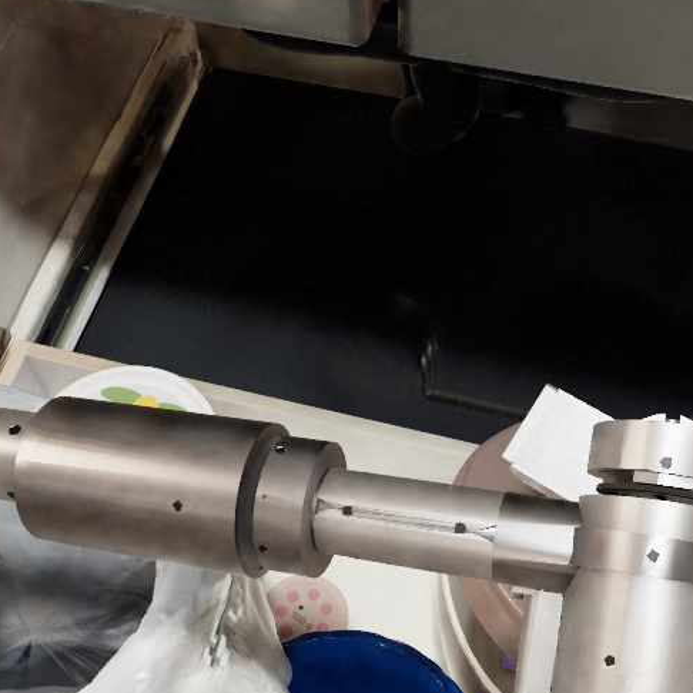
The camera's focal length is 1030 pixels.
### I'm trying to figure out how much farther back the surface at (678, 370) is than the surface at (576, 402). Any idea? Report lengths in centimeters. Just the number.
64.3

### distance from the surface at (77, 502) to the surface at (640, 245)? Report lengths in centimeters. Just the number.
98.2

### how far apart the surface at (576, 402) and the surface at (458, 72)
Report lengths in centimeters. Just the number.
49.7

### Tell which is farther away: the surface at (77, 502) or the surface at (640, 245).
surface at (640, 245)

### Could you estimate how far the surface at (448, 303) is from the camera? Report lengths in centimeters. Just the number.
120.3

